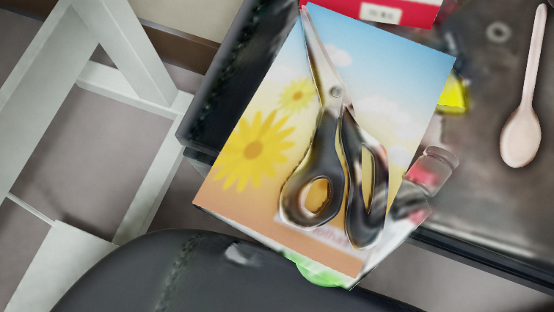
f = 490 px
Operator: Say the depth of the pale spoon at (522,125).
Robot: 0.376 m
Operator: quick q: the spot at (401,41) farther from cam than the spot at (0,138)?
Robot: No
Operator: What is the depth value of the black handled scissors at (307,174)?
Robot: 0.356 m
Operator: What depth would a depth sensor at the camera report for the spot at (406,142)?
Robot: 0.368 m
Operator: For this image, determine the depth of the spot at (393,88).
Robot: 0.387 m
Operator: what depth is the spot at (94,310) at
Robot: 0.417 m
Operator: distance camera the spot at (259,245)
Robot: 0.436 m
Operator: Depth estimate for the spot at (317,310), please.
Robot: 0.404 m
